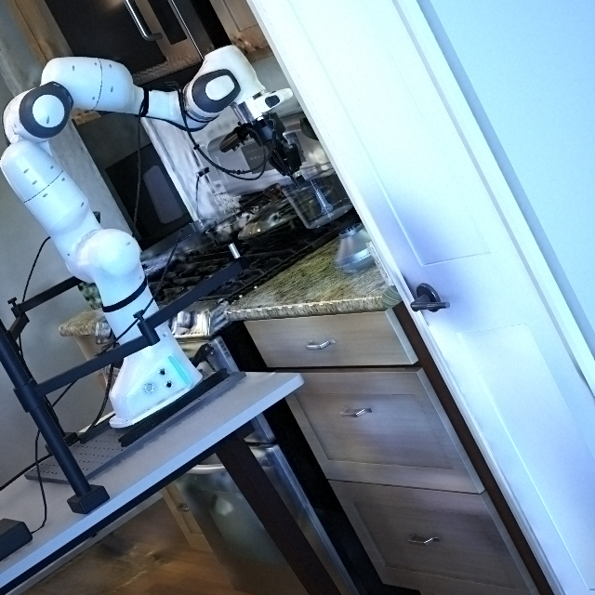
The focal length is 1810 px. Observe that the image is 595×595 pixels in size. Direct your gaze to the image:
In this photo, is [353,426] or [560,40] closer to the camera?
[560,40]

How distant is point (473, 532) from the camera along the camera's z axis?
12.865ft

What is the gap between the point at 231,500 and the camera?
15.692ft

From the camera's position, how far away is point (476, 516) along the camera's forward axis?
3.871 m

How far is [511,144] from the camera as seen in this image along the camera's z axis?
3.119 m

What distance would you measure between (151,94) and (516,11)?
3.639 ft

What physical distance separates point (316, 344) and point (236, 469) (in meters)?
0.413

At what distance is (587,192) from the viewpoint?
10.455ft

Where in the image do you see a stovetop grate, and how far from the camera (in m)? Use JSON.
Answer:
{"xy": [190, 267], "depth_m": 5.022}

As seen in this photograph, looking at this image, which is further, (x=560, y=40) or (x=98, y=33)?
(x=98, y=33)

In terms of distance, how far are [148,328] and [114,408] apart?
57.1 centimetres

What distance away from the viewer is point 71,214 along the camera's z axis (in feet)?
12.422

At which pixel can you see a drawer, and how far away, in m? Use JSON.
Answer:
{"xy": [409, 536], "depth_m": 4.200}

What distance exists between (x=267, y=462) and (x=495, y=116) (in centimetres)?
152.8

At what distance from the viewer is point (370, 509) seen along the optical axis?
4.299 metres

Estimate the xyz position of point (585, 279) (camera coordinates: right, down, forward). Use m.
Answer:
(0.504, -0.032, 3.176)

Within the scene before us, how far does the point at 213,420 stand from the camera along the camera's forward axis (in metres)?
3.643

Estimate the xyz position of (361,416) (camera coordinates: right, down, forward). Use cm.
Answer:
(14.3, 26.9, 407.6)

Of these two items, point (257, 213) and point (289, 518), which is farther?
point (257, 213)
